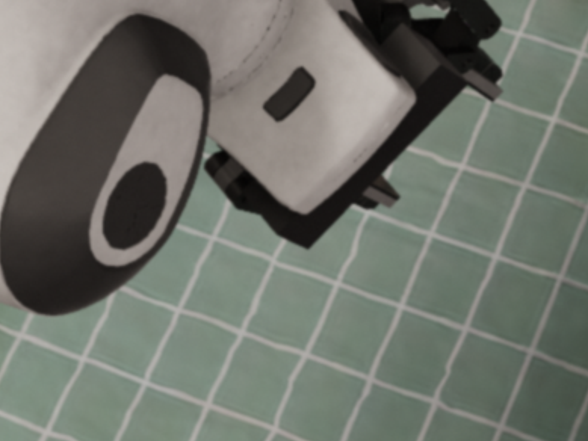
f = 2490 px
**What is the direct line distance between the surface at x=398, y=188 and the surface at x=176, y=67? Round it.**
About 0.6 meters.

**I need to know if the surface at x=176, y=67 is closer than 2 meters to the camera.**
Yes.

**From the camera's point of view, is the surface at x=300, y=400 more than 0.65 meters away?**
Yes.

